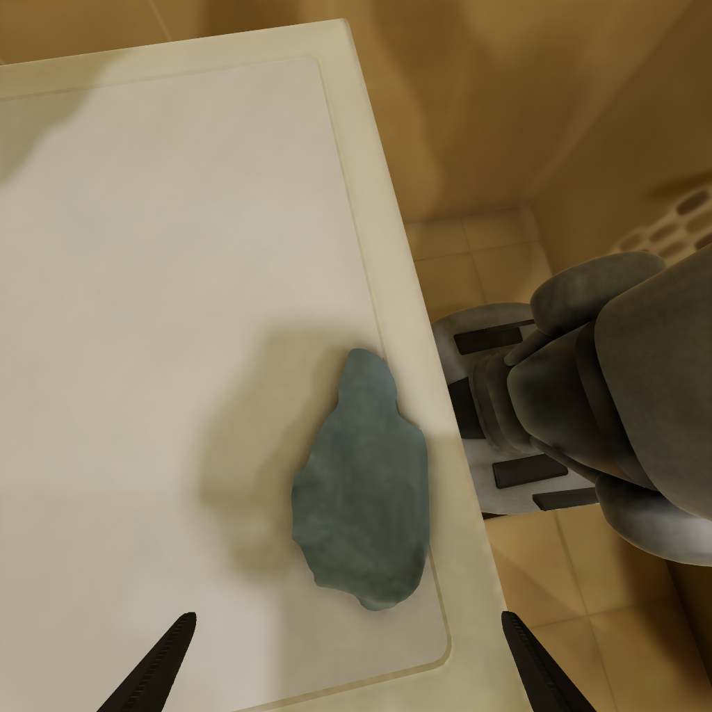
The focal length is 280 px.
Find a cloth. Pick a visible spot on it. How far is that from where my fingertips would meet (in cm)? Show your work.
Where the fingertips would meet: pixel (349, 582), depth ≈ 9.7 cm
Cloth: pixel (379, 464), depth ≈ 13.3 cm
Ahead = object depth − fingertip depth = 13.3 − 9.7 = 3.6 cm
Right of the fingertips ≈ 1.4 cm
Down from the fingertips ≈ -2.8 cm
Total distance = √(ahead² + right² + down²) = √(3.6² + 1.4² + (-2.8)²) = 4.8 cm
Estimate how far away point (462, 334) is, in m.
0.745
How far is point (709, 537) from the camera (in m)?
0.212
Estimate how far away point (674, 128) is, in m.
0.654
